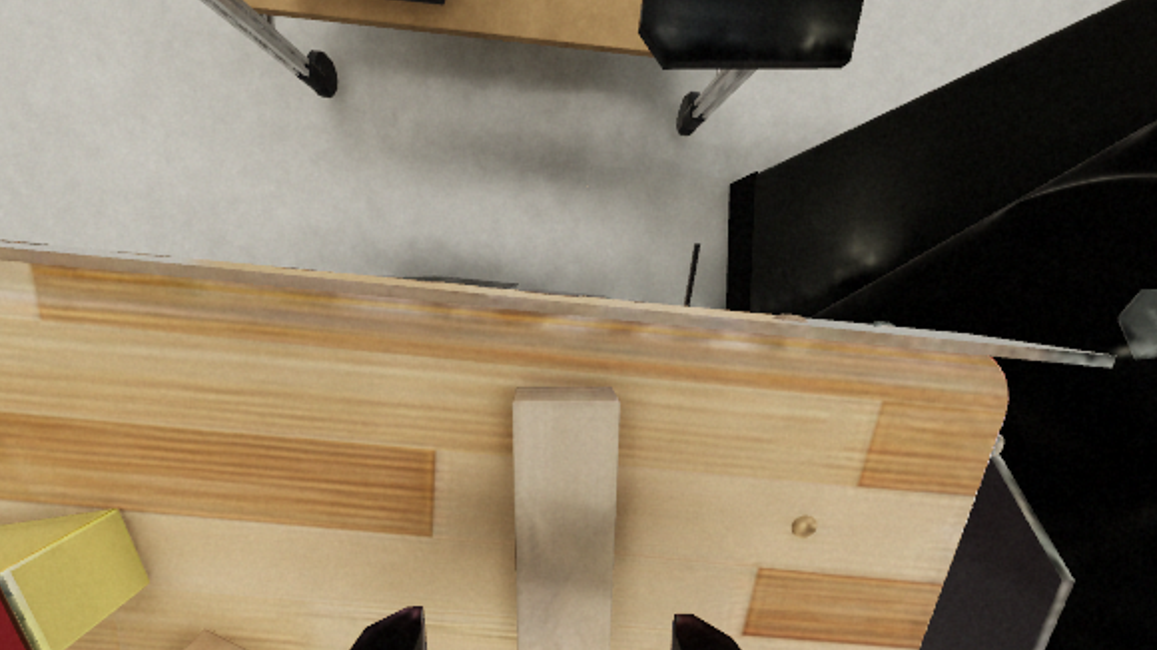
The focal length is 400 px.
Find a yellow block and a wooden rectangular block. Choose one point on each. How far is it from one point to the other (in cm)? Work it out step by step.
Yellow block: pixel (70, 585), depth ≈ 11.3 cm
Wooden rectangular block: pixel (575, 595), depth ≈ 11.9 cm
Difference in the image plane ≈ 14.5 cm
Depth difference = 11.9 − 11.3 = 0.6 cm
Straight-line distance = √(difference in the image plane² + depth difference²) = √(14.5² + 0.6²) = 14.5 cm
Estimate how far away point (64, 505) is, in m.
0.129
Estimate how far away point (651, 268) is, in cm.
63.7
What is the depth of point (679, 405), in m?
0.121
